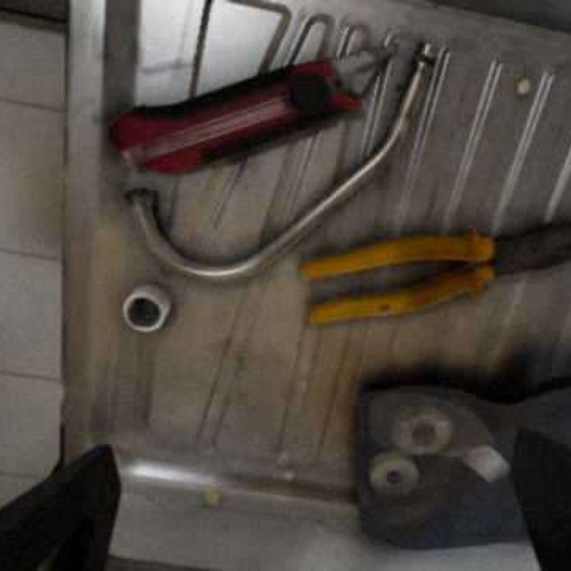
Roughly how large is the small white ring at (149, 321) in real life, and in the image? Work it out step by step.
Physical size: about 3.4 cm
Edges: (135, 328), (158, 287)
Apparent size = sqrt((158 - 135)^2 + (328 - 287)^2) = 47 px
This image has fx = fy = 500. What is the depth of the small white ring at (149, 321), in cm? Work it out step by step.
Depth = focal length * physical size / apparent size = 500 * 3.4 / 47 = 36.2 cm
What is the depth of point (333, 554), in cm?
43.1
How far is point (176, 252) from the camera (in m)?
0.353
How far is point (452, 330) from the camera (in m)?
0.390
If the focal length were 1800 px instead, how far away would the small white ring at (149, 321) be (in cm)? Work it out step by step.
Depth = focal length * physical size / apparent size = 1800 * 3.4 / 47 = 130.2 cm
